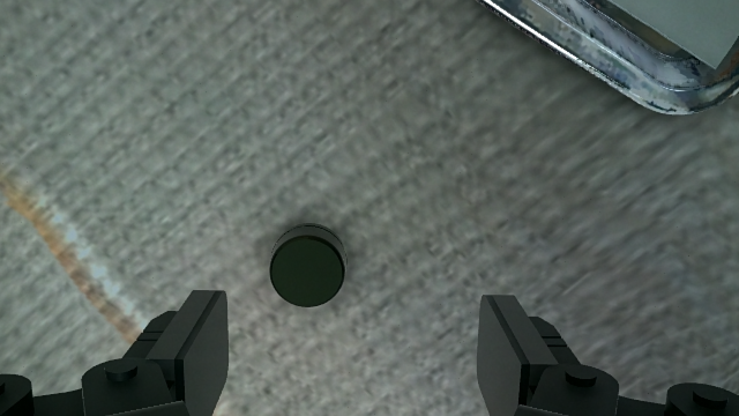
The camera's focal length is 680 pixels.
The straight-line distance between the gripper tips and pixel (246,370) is 15.9 centimetres.
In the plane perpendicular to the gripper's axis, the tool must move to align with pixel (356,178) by 0.0 centimetres to the right and 1.0 centimetres up.
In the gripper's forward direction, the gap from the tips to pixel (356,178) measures 13.2 centimetres.
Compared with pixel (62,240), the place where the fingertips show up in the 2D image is lower.
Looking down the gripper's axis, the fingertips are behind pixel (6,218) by 13.0 centimetres.
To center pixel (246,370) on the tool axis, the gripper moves 4.8 centimetres to the left and 7.5 centimetres down.
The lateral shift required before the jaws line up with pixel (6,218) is 14.3 centimetres to the left.
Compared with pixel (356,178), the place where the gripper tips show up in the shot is lower.
